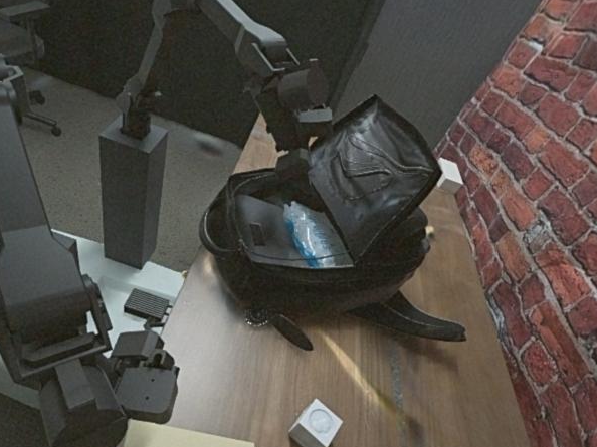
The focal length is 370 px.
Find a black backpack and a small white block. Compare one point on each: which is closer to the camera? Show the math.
Black backpack: at (387, 196), depth ≈ 67.9 cm
Small white block: at (317, 416), depth ≈ 57.9 cm
Compare the depths: 57.9 < 67.9
Closer to the camera: small white block
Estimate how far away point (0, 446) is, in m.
1.204
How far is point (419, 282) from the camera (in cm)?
93.4
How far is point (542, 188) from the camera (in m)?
0.942
